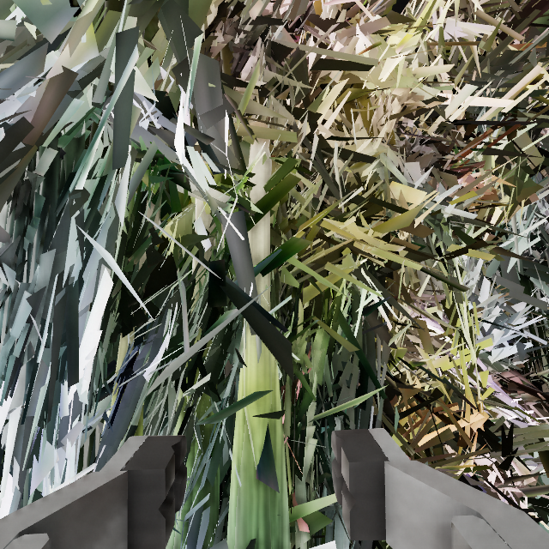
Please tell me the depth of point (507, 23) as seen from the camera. ~11.7 inches
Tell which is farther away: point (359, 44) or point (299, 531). point (359, 44)
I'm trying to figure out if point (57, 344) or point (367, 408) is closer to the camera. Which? point (57, 344)
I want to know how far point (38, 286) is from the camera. ~8.4 inches
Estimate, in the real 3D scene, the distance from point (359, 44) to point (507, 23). ~5.9 inches
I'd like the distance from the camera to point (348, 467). ~2.6 inches
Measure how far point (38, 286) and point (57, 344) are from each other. ~2.1 inches
